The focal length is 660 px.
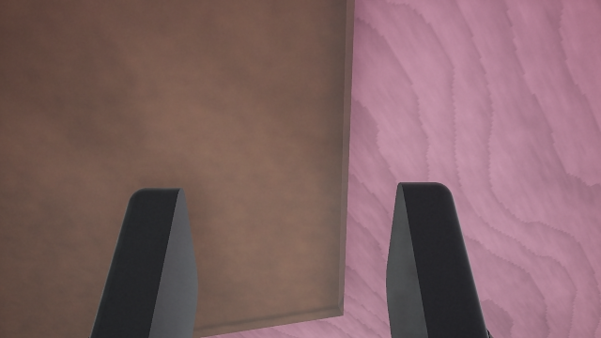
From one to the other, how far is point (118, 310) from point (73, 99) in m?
0.04

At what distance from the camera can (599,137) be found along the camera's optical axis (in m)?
0.11

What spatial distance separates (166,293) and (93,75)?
0.117 ft

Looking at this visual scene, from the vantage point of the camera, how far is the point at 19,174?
10.5 cm

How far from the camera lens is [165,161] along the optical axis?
0.10m

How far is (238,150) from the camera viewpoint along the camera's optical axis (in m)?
0.10

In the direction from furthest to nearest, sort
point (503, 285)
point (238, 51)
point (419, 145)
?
point (503, 285), point (419, 145), point (238, 51)

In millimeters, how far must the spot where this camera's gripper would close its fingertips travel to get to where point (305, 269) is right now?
32

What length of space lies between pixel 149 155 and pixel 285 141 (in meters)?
0.02

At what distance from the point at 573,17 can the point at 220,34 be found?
50mm

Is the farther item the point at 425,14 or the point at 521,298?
the point at 521,298

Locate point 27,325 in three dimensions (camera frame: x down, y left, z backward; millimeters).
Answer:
(31, 55, -133)

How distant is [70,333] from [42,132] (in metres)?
0.05

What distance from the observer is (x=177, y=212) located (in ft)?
0.26

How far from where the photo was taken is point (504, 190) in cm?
11.8

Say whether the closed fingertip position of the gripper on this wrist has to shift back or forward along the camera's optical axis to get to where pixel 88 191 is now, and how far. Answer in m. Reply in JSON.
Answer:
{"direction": "forward", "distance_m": 0.017}

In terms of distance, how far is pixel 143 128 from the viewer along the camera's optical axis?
98 millimetres

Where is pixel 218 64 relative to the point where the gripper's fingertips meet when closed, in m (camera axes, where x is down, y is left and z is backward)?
(-0.023, 0.010, -0.001)

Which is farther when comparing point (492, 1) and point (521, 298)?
point (521, 298)

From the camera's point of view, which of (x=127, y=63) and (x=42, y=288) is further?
(x=42, y=288)

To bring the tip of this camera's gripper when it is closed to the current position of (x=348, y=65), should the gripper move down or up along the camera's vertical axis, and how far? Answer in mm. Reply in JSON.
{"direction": "up", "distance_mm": 23}

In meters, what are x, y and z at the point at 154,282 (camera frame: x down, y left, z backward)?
(0.012, 0.015, -0.070)

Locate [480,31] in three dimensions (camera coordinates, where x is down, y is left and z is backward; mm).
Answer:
(-20, -26, -96)

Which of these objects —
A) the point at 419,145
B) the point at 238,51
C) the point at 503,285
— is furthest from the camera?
the point at 503,285

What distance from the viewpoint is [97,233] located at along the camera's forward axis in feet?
0.37

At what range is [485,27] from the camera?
0.315ft

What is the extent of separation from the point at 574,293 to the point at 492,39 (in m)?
0.07
